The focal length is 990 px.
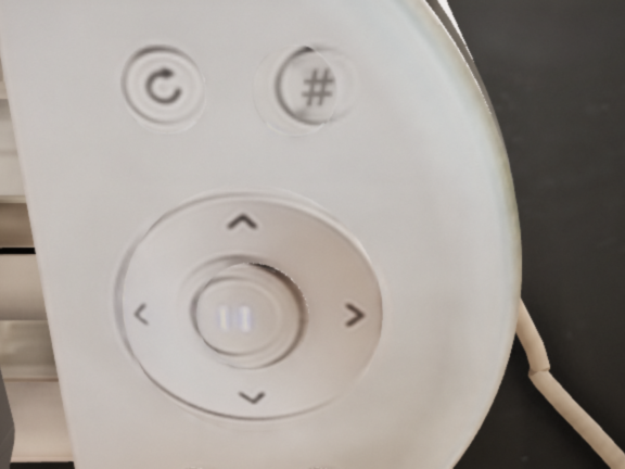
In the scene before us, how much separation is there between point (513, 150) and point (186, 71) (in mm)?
121

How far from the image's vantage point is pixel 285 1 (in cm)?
12.1

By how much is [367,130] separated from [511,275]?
0.032 m

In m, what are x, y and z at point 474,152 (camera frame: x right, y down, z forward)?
(0.022, -0.011, 0.130)

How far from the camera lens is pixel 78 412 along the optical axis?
0.155m

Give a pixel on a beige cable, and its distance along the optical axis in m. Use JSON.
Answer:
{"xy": [528, 328], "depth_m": 0.217}

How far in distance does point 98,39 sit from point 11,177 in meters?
0.080

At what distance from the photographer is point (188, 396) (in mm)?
152

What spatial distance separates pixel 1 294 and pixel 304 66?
0.099 meters

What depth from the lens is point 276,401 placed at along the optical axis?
0.500 ft

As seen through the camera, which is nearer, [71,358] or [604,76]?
[71,358]

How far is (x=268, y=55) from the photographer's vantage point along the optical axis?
0.124 meters

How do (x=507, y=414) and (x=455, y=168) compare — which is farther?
(x=507, y=414)

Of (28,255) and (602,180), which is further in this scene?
(602,180)

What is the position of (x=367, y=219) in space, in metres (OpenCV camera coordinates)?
(0.008, -0.002, 0.136)

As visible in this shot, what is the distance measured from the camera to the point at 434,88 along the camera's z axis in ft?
0.413

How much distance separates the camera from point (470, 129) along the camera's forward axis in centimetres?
12.9

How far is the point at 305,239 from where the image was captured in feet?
0.451
